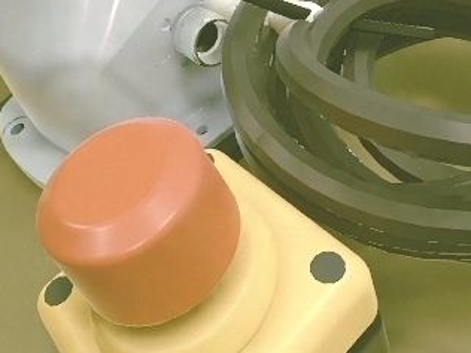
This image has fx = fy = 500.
The span of the emergency stop button @ (122,231) from edge to edge is 4 cm.
The camera is separated from the emergency stop button @ (122,231) by 9 cm.
